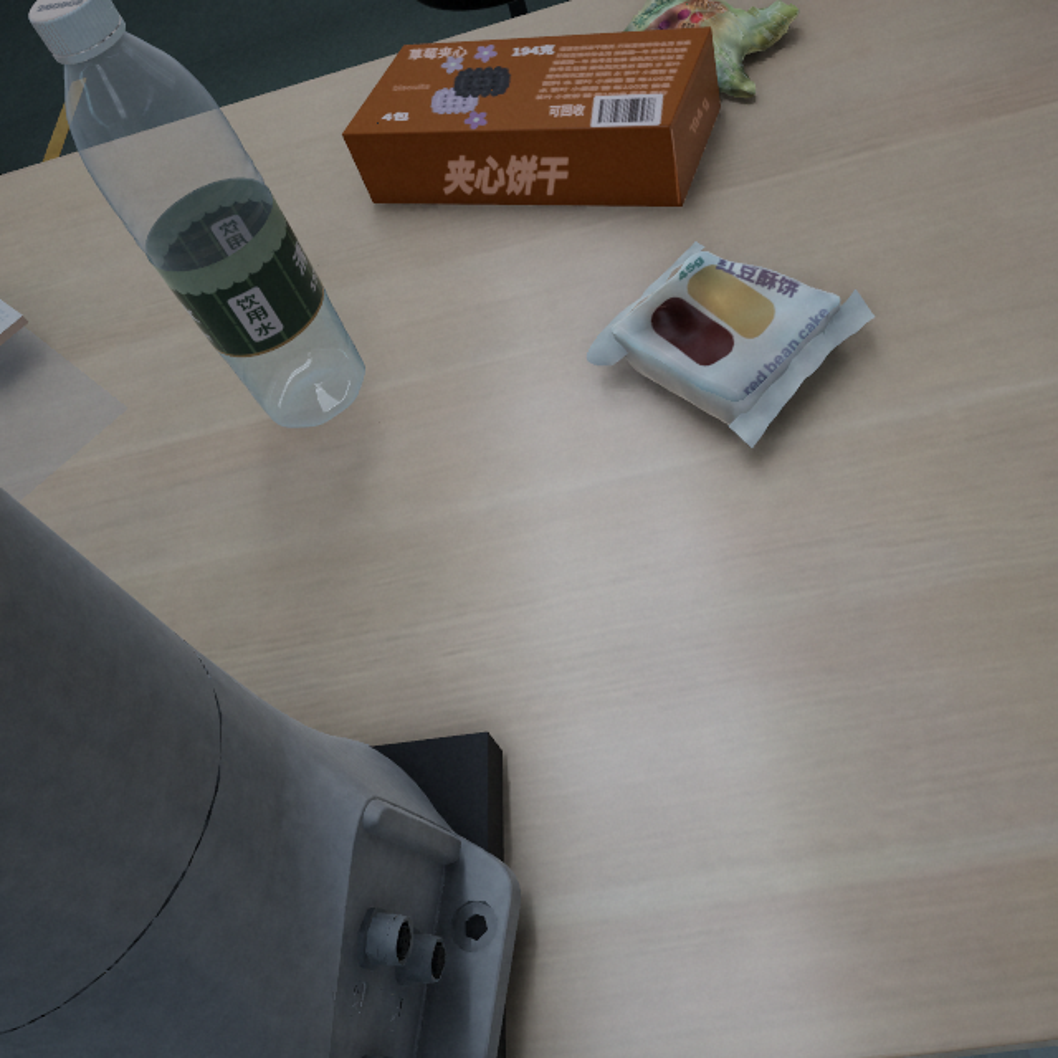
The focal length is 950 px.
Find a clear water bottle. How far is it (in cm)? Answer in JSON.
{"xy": [169, 142], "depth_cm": 38.1}
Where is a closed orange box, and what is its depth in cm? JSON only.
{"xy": [602, 138], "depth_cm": 52.5}
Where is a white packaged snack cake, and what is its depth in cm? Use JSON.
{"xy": [751, 343], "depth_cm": 43.3}
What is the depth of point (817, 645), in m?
0.38
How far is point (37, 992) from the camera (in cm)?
20.1
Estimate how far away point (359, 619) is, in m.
0.44
